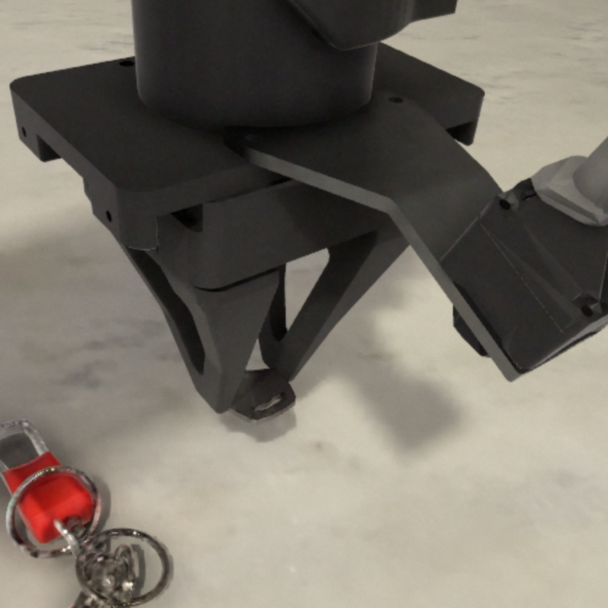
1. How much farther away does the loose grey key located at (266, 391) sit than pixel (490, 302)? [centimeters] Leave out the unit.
11.3
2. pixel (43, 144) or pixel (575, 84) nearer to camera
pixel (43, 144)
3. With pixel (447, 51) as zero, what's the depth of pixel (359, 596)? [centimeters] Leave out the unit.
-44.6
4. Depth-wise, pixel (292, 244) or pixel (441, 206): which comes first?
pixel (441, 206)
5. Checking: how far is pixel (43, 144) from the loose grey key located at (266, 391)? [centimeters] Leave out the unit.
10.7
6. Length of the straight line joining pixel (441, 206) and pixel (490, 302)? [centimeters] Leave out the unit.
2.3
